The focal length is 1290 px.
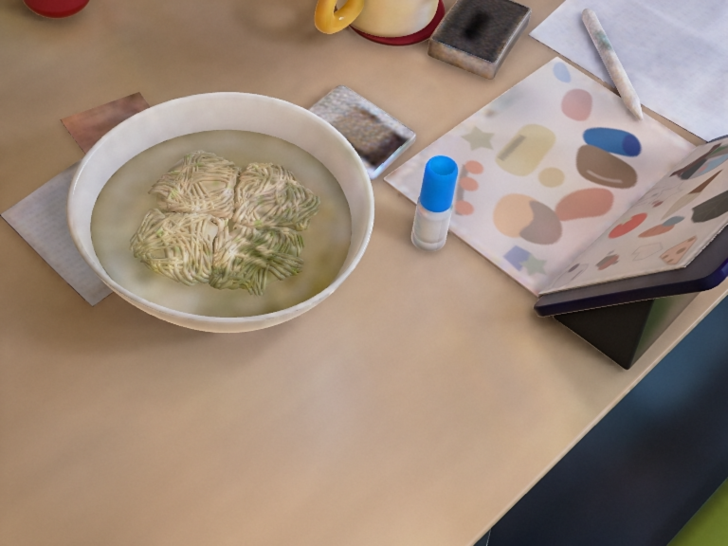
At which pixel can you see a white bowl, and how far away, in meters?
(333, 172), 0.933 meters

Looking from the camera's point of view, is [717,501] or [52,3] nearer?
[52,3]

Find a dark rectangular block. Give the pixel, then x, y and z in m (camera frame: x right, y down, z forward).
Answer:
(464, 45), at (0.087, -0.196, 1.116)

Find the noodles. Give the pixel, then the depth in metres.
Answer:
[192,190], 0.909 metres

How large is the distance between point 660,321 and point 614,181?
16.4 centimetres

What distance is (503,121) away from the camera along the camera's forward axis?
108.6cm

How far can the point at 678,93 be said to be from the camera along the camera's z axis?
3.704ft

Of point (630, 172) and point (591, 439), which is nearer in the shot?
point (630, 172)

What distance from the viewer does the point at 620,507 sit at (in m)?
1.720

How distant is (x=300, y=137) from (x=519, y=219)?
194 millimetres

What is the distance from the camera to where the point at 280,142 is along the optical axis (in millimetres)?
949

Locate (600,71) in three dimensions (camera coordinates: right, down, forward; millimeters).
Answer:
(208, -177, 1138)

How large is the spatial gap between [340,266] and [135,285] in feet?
0.455

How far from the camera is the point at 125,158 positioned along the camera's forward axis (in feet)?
3.029

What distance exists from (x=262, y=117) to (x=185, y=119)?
56 mm

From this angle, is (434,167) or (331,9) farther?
(331,9)

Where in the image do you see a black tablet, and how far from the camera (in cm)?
(596, 310), 92.6 cm

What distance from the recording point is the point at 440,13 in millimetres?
1161

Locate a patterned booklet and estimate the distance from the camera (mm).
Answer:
(526,177), 1049 mm

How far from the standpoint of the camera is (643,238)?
37.39 inches

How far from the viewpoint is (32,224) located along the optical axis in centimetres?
98.0

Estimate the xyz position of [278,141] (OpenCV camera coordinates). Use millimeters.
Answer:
(-63, -96, 949)
